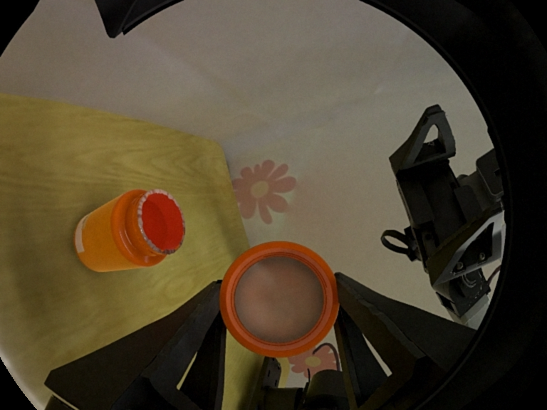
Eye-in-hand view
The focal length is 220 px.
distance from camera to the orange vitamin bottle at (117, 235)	10cm.
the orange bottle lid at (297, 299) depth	10cm.
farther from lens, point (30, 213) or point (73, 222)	Point (73, 222).
